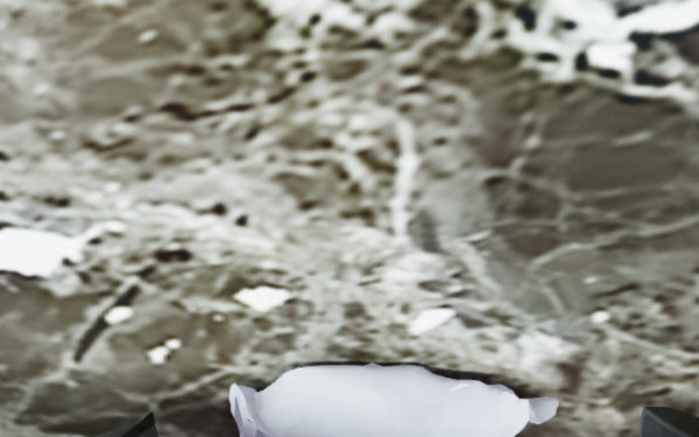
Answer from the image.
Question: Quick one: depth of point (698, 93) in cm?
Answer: 19.4 cm.

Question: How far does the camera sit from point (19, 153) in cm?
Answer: 19.6 cm.

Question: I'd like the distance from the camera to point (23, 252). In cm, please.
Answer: 20.3 cm.

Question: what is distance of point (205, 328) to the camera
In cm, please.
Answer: 21.0 cm.

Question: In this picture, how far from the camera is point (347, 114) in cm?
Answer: 19.4 cm.

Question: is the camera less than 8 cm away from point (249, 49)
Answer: No.

